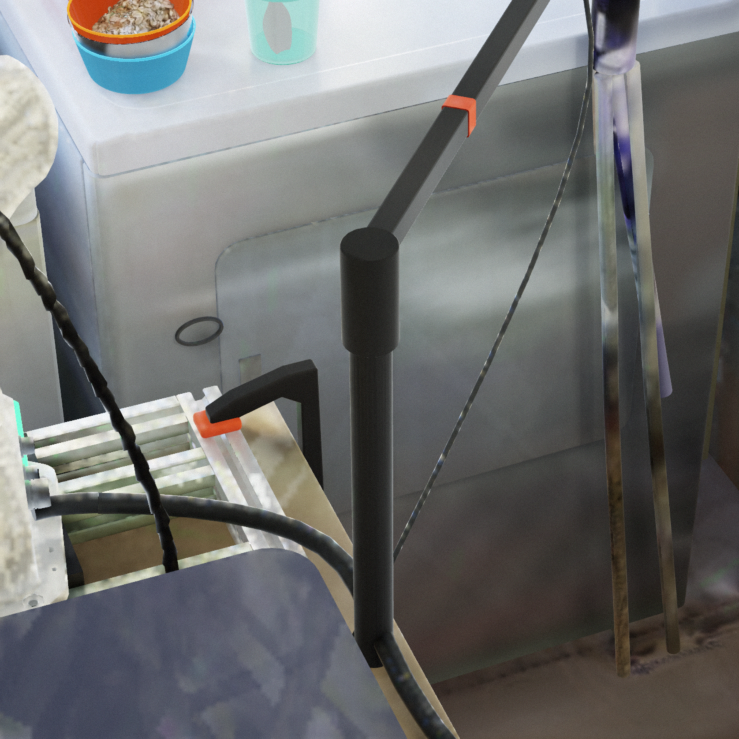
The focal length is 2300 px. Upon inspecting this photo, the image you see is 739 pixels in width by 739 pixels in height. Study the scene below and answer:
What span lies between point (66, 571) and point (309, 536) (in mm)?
189

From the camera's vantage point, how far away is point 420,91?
7.463ft

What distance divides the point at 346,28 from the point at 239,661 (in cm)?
101.2

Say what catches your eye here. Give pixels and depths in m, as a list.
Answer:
- bowl (165,43): 2.193 m

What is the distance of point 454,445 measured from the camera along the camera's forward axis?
8.518ft

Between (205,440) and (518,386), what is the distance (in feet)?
2.406

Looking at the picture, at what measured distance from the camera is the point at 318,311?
239.6cm

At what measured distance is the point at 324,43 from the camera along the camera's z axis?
7.566 feet

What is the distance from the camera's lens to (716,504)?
312.2cm

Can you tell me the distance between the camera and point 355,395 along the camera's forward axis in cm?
159.1

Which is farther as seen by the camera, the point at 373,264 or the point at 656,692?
the point at 656,692

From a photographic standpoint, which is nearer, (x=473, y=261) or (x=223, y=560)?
(x=223, y=560)

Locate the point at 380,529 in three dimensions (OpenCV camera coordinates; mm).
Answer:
(8, 116, 1668)

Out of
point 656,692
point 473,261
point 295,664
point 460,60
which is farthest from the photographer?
point 656,692

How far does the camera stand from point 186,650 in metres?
1.477

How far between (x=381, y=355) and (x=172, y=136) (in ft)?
2.284

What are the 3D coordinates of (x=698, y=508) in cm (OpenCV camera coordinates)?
(44.5, 18.9, 311.5)

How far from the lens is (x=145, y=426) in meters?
1.926
